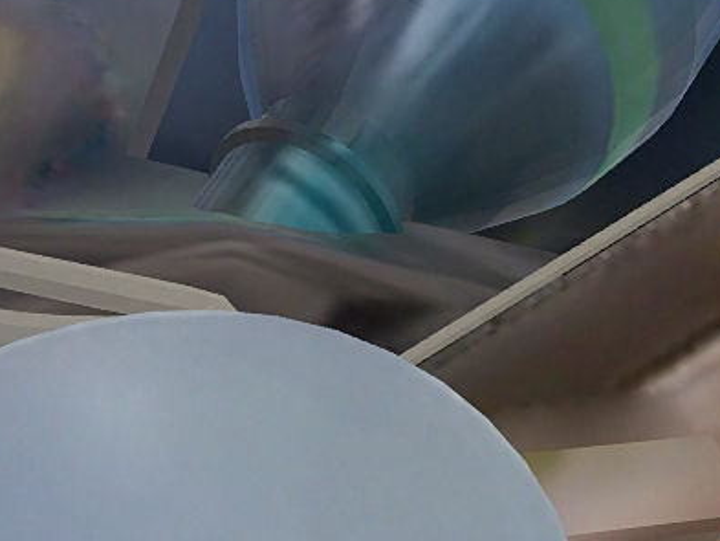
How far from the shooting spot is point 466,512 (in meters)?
0.271

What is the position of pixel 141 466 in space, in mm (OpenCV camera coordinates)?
(-20, 18, 268)

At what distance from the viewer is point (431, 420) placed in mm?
278

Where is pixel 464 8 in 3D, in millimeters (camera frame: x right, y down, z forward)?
(16, -40, 452)

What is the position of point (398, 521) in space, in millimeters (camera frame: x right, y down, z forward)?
(4, 23, 269)

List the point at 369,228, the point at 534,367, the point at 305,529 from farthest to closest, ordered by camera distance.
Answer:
the point at 369,228 > the point at 534,367 > the point at 305,529

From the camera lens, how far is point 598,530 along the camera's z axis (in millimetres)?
361

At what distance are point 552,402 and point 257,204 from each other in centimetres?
8.2

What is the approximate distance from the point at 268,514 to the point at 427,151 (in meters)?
0.196

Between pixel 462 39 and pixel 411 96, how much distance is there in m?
0.012

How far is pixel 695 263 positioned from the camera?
388 mm

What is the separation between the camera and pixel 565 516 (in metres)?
0.361

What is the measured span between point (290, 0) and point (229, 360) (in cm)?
19.0

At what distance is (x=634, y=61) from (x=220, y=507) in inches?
8.56

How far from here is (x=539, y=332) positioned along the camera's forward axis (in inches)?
14.94

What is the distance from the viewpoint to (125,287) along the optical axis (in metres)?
0.376

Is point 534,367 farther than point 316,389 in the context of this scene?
Yes

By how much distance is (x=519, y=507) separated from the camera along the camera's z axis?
27.3cm

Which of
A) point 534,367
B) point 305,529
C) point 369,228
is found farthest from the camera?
point 369,228

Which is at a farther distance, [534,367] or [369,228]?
[369,228]

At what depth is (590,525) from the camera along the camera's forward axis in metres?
0.361

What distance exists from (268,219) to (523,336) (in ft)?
0.234

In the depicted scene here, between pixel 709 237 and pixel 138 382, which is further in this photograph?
pixel 709 237
